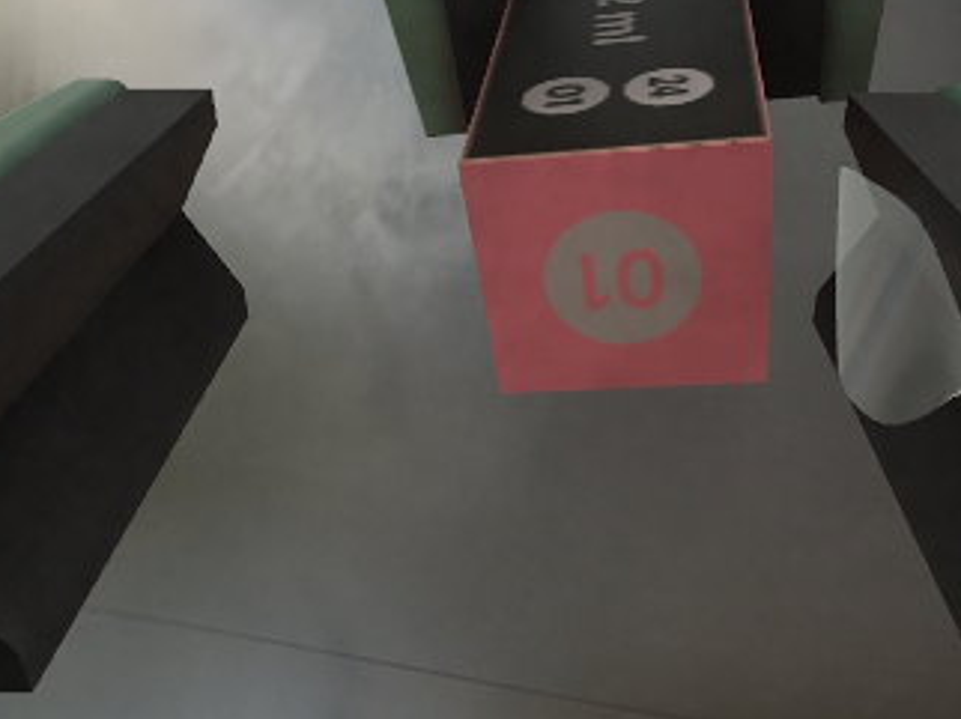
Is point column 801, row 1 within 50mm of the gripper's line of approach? yes
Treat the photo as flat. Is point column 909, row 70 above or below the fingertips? In the photo, point column 909, row 70 is above the fingertips.
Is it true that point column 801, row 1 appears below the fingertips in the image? No.
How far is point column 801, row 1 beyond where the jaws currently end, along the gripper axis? About 1.2cm, forward only.
